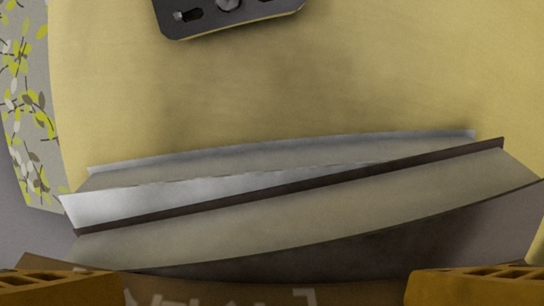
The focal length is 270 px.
In order to align with the grey-brown book seen at <454, 190>, should the arm translate left or right?
right

How far ahead of your fingertips is the grey-brown book seen at <454, 190>, counting only the way the gripper faces? [cm]
1.5

how much do we translate the arm in the plane at right angles to the fingers to target the white book seen at <261, 168>
[cm]
0.1 left; 3.6 up

Distance the end effector must still advance to draw even with the white book seen at <261, 168>? [cm]
6.0

quick one: wrist camera frame, up or down for the fingers to point at the grey-brown book seen at <454, 190>
up

